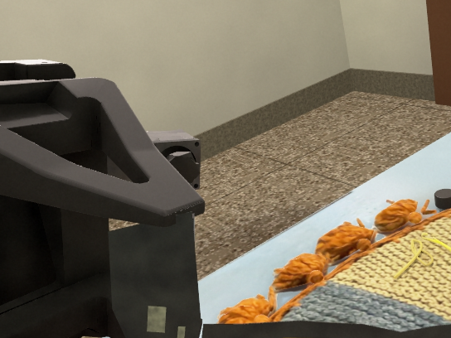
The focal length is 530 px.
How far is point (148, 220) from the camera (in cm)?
12.0
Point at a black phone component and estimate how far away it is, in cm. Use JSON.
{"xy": [164, 268], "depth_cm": 12.5}
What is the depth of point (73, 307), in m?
0.18
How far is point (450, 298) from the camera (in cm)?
30.0
